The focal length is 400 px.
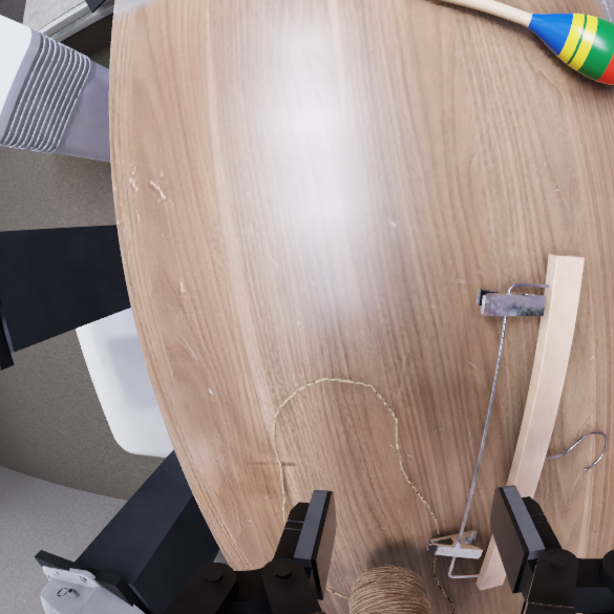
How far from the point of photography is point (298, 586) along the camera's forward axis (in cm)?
9.1

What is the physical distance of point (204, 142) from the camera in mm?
290

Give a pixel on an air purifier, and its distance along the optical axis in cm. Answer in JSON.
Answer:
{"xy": [23, 85], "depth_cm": 62.6}

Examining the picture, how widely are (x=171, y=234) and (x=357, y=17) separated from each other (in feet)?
0.745

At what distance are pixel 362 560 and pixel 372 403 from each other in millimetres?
195

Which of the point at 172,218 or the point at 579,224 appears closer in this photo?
the point at 579,224

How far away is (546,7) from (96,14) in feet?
4.394

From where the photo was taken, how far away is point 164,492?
71.0 centimetres

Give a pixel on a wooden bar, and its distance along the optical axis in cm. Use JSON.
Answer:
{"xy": [562, 310], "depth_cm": 24.5}

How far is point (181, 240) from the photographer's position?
1.023ft

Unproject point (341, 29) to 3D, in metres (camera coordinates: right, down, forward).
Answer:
(0.018, -0.208, 0.248)

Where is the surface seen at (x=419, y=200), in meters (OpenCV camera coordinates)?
(0.079, -0.075, 0.267)

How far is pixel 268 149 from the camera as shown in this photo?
0.281 metres

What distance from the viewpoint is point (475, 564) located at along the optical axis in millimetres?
337

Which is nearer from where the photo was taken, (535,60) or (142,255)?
(535,60)

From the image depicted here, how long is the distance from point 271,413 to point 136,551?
46.1cm

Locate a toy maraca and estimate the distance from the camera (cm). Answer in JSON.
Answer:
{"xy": [596, 51], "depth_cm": 17.5}

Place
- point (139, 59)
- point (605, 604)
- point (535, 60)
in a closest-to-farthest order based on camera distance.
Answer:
point (605, 604)
point (535, 60)
point (139, 59)

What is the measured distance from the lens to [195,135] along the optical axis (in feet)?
0.952

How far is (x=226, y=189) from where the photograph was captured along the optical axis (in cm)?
29.4
